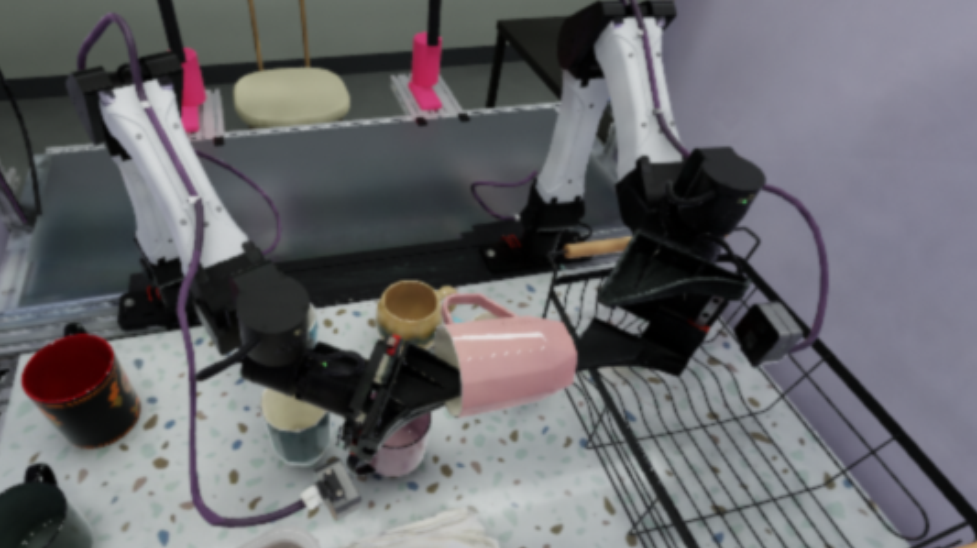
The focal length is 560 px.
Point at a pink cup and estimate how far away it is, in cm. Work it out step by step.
Location: (534, 372)
Opposite edges: (440, 358), (569, 334)
Size in pixels = sqrt((569 - 440)^2 + (358 - 334)^2) = 131 px
Real size ≈ 12.0 cm
Distance = focal length * real size / size in pixels = 560 * 12.0 / 131 = 51.3 cm
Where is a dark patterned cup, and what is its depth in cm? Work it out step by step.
Location: (79, 398)
Opposite edges: (44, 346), (126, 434)
Size in pixels = sqrt((126 - 44)^2 + (434 - 346)^2) = 120 px
Real size ≈ 15.0 cm
Distance = focal length * real size / size in pixels = 560 * 15.0 / 120 = 70.0 cm
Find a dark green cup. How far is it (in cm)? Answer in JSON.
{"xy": [13, 532], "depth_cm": 63.0}
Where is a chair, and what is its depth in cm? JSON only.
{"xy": [261, 110], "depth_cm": 195.2}
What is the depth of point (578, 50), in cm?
70.1
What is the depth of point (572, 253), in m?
0.732
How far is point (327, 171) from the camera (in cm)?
115.5
